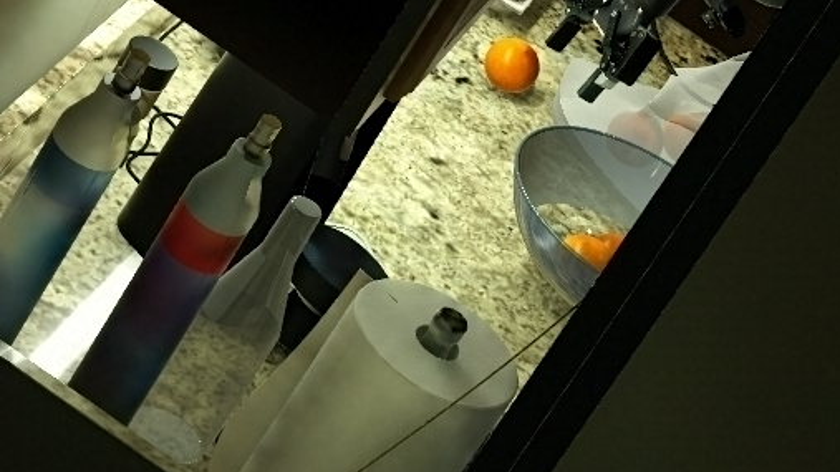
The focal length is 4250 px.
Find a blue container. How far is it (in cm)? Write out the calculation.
Pixel: (80, 158)
Endpoints: (28, 169), (94, 208)
Span in the image = sqrt((94 - 28)**2 + (208 - 169)**2) = 77 px
Real span ~ 6.5 cm
Depth = focal length * real span / span in the image = 4250 * 6.5 / 77 = 358.8 cm
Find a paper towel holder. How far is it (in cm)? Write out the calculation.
Pixel: (439, 343)
Endpoints: (430, 352), (457, 311)
Span in the image = sqrt((457 - 430)**2 + (352 - 311)**2) = 49 px
Real span ~ 4.2 cm
Depth = focal length * real span / span in the image = 4250 * 4.2 / 49 = 364.3 cm
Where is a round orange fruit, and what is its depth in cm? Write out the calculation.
Pixel: (517, 63)
Endpoints: (483, 65), (539, 65)
Span in the image = 539 - 483 = 56 px
Real span ~ 6.1 cm
Depth = focal length * real span / span in the image = 4250 * 6.1 / 56 = 462.9 cm
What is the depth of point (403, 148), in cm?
443.0
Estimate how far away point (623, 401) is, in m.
3.333
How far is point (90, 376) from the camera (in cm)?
368.5
